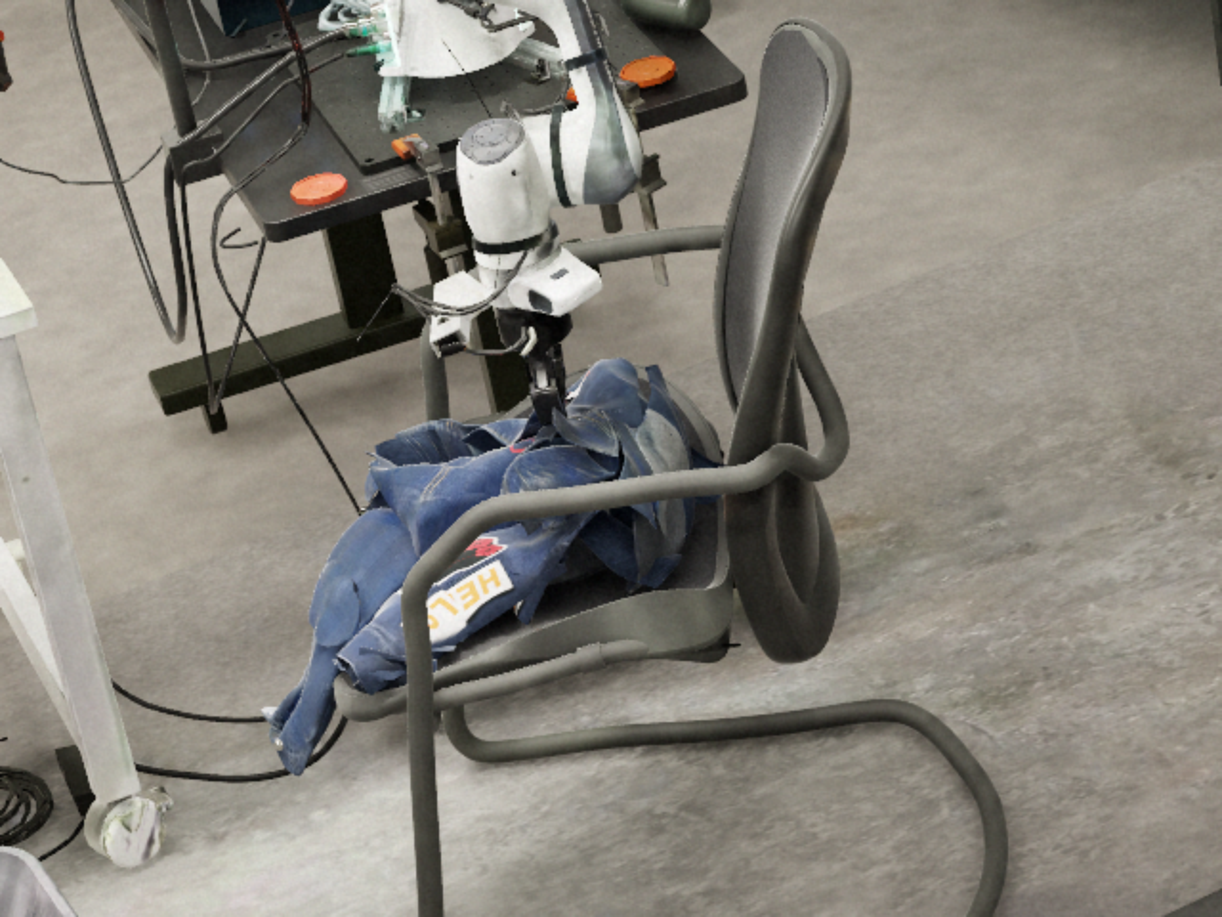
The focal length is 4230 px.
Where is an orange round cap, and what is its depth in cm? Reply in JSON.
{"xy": [644, 71], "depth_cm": 478.3}
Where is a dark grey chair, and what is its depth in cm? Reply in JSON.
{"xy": [778, 237], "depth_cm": 423.4}
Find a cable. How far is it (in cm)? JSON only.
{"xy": [182, 277], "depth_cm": 494.2}
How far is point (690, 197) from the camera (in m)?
6.258
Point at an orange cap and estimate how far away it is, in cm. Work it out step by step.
Position in the image: (310, 191)
Opposite edges: (290, 196), (347, 182)
Size in the image = √((347 - 290)² + (196 - 182)²) = 59 px
Actual size ≈ 6.5 cm
Depth = focal length × actual size / size in the image = 4230 × 6.5 / 59 = 466.0 cm
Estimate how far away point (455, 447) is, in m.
4.628
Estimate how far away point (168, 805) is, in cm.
494.5
